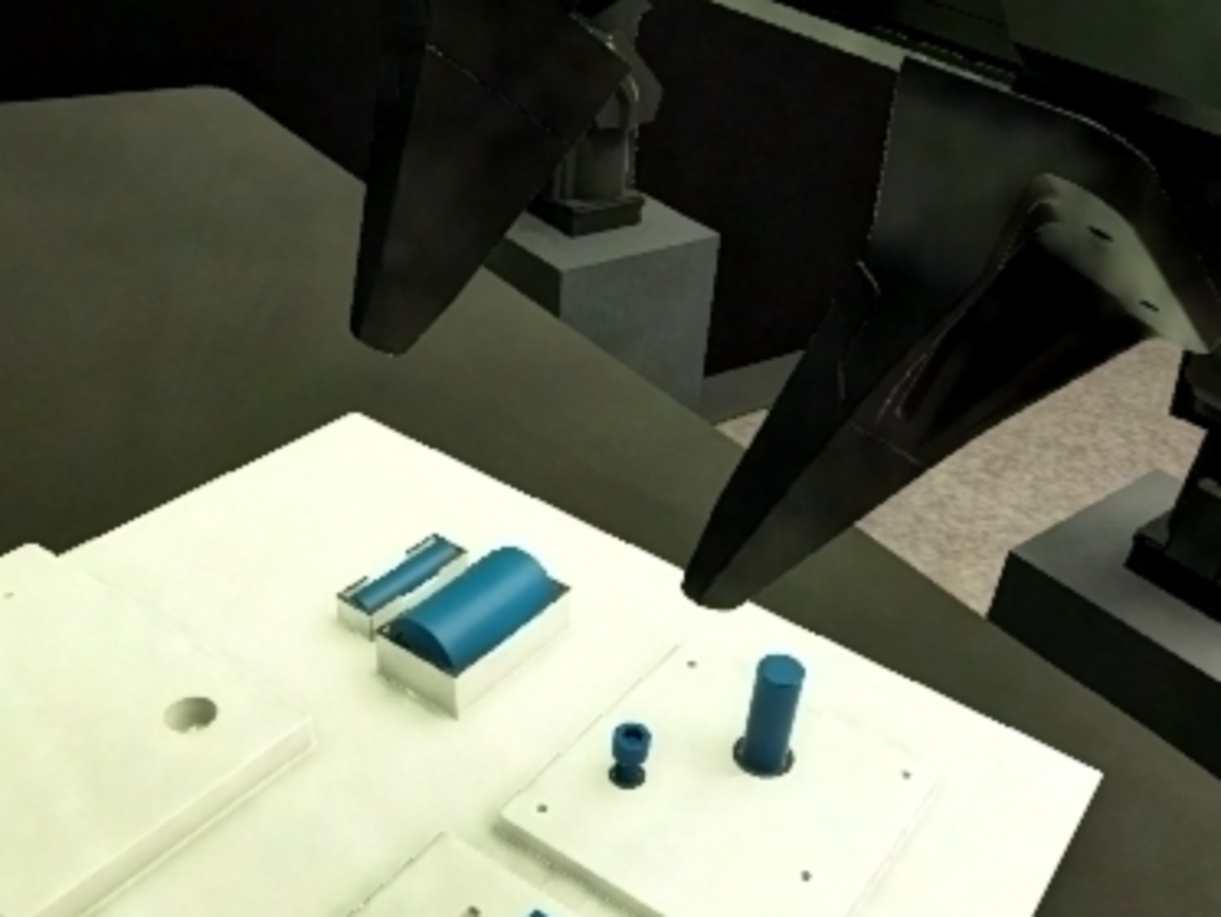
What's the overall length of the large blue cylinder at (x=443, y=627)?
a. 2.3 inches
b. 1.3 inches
a.
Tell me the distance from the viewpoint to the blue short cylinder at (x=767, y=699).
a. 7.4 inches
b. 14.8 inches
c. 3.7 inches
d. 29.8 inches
b.
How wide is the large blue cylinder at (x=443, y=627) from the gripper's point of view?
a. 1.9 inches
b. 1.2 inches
b.
